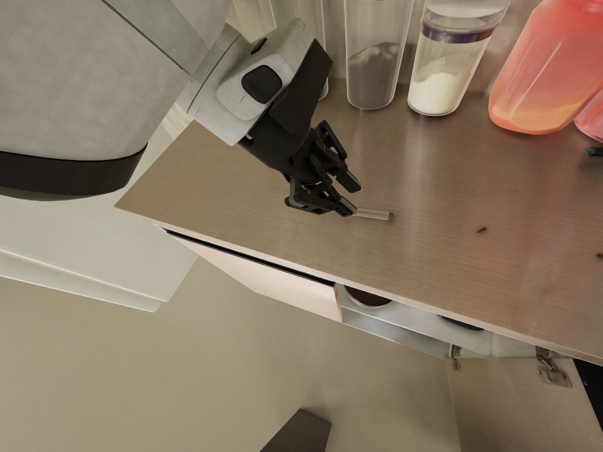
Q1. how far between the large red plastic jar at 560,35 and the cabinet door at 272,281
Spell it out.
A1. Sixty-eight centimetres

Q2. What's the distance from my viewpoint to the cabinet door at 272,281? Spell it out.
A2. Sixty-two centimetres

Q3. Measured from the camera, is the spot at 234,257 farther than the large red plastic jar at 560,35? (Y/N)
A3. Y

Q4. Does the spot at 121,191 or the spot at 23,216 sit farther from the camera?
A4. The spot at 121,191

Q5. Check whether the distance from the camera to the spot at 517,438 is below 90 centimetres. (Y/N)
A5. Y

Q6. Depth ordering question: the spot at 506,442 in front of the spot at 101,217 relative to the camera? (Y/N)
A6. Y

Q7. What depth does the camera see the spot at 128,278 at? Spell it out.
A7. One hundred five centimetres

